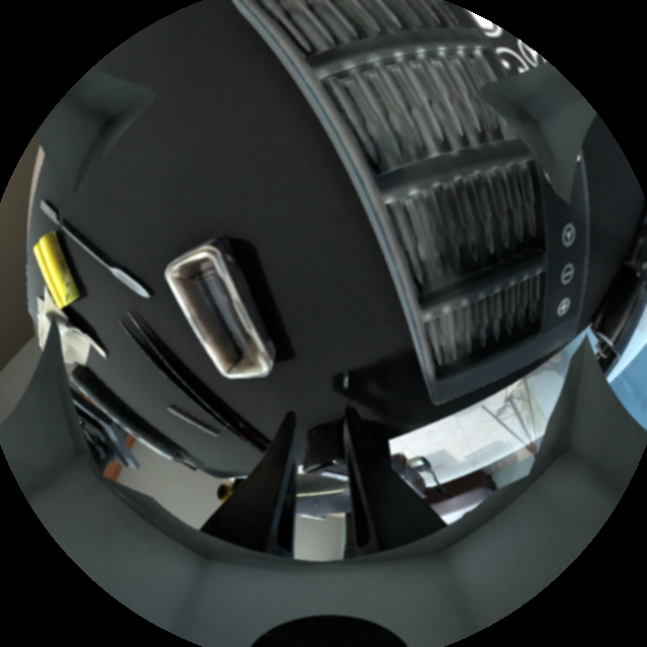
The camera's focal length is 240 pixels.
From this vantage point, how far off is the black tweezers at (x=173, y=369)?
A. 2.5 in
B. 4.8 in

B

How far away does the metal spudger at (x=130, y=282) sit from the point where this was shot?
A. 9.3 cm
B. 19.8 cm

A

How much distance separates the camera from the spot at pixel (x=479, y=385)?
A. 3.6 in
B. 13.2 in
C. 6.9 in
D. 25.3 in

A

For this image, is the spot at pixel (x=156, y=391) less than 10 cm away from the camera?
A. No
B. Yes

A

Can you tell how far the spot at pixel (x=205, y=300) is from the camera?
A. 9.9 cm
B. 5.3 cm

A

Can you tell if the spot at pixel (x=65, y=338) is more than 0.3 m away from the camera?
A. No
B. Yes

A

